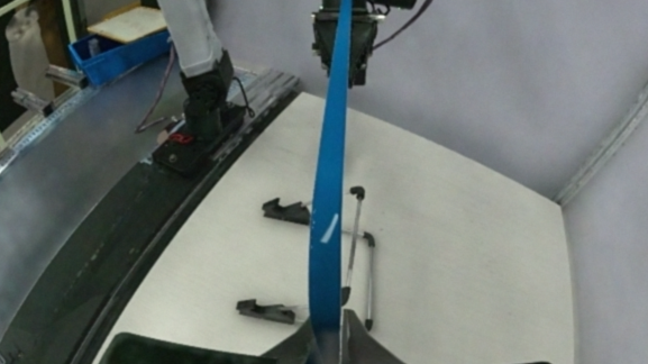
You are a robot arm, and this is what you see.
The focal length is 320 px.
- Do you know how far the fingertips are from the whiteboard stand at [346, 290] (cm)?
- 17 cm from the fingertips.
